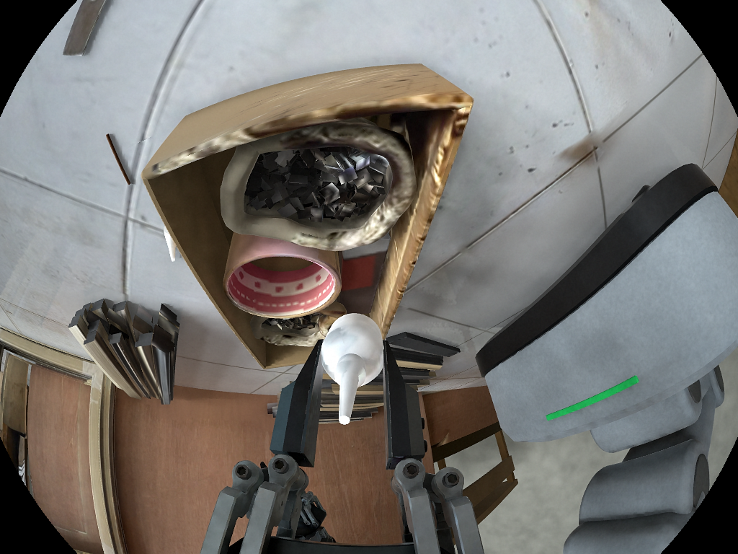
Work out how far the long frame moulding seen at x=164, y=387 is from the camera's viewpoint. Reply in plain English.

34.3 cm or so.

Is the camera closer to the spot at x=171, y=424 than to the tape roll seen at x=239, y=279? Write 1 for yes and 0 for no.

0

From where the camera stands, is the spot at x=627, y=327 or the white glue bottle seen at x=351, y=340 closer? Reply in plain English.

It looks like the white glue bottle seen at x=351, y=340 is nearer.

